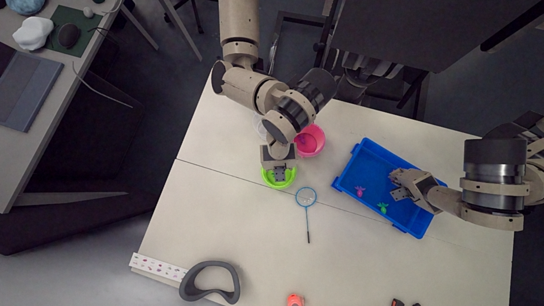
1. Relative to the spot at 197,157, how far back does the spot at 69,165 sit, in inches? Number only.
15.8
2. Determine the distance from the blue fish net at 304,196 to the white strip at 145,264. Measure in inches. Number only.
23.7
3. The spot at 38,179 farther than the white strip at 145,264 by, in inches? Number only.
17.2
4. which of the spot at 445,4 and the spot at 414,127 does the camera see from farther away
spot at 414,127
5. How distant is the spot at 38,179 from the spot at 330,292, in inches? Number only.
64.3
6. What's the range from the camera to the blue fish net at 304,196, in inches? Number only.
27.1
